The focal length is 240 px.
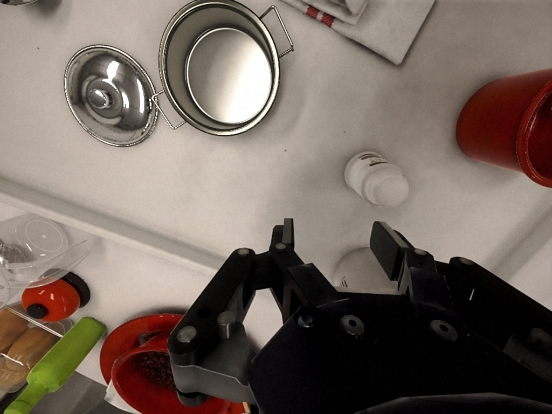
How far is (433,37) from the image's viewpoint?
0.695 feet

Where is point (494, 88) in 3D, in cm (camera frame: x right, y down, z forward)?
(18.9, -10.3, 20.5)

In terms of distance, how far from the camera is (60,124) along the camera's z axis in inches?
9.84

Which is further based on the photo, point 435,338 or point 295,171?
point 295,171

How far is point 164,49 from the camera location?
0.188 meters

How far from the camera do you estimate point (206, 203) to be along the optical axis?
0.913ft

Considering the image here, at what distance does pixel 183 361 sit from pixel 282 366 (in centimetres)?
2.9

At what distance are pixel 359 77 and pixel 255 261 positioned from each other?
20.5 cm

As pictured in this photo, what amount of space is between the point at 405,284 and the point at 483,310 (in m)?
0.032

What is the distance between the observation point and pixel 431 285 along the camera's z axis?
9.0cm

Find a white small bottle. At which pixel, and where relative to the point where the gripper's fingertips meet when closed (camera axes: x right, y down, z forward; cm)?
(391, 185), offset (5.5, -3.4, 2.1)

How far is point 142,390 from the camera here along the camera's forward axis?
353 mm

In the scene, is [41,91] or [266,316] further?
[266,316]

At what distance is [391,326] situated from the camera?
0.080 meters

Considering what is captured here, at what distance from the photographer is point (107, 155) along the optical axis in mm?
261

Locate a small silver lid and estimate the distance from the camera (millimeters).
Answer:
(90,89), 225 millimeters

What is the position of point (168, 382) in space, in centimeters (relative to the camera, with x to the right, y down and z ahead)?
(-16.0, 26.3, 35.5)

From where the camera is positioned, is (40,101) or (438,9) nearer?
(438,9)

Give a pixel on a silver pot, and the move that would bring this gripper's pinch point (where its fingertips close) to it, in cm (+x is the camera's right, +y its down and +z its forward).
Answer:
(237,93), offset (-7.6, -12.7, 6.2)

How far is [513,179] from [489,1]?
0.567 ft

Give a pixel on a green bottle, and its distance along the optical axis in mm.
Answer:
(49, 375), 286 mm
